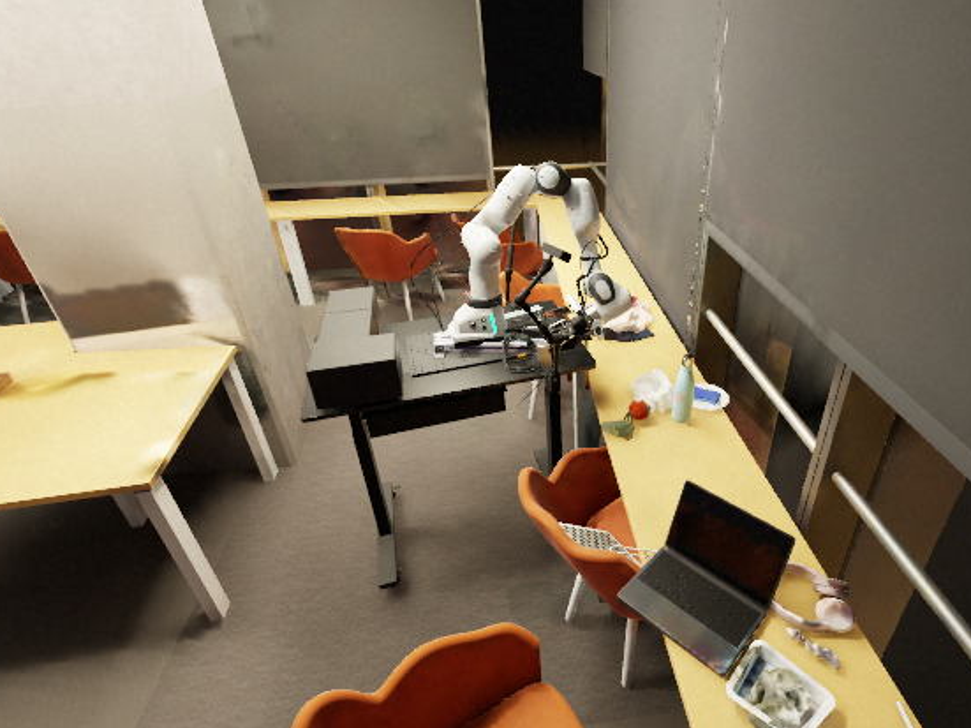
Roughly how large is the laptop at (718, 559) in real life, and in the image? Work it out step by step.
Real size ≈ 35.2 cm
Opposite edges: (671, 639), (748, 511)
Apparent size = √((748 − 671)² + (639 − 511)²) = 149 px
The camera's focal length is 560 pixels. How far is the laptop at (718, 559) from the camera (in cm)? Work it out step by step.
Depth = focal length × real size / apparent size = 560 × 35.2 / 149 = 132.3 cm
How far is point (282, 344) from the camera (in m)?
2.960
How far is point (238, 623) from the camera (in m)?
2.171
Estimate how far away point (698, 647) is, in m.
1.269
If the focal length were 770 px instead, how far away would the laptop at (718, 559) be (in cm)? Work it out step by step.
Depth = focal length × real size / apparent size = 770 × 35.2 / 149 = 181.9 cm
